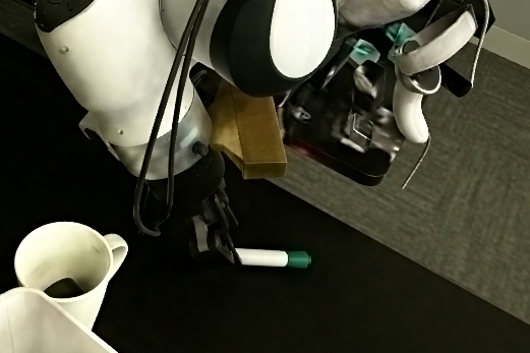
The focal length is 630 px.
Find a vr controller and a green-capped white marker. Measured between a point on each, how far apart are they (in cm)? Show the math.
Vr controller: pixel (418, 62), depth ≈ 69.4 cm
Green-capped white marker: pixel (265, 256), depth ≈ 69.7 cm
Offset in the image plane ≈ 27.1 cm
Depth offset = 69.7 - 69.4 = 0.3 cm
Straight-line distance = sqrt(offset in the image plane^2 + depth offset^2) = sqrt(27.1^2 + 0.3^2) = 27.1 cm
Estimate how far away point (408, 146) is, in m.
2.05
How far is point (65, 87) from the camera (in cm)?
84.8
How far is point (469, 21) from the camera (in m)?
0.68
